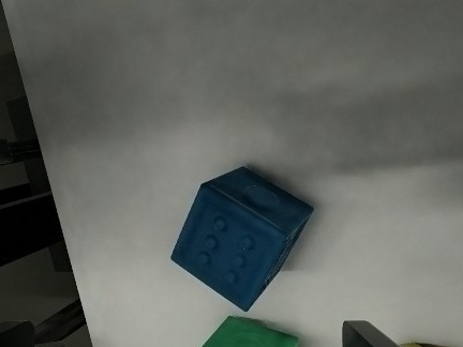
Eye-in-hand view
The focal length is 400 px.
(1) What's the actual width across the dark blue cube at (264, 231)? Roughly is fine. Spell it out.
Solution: six centimetres
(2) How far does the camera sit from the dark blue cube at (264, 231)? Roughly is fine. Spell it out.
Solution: twenty centimetres
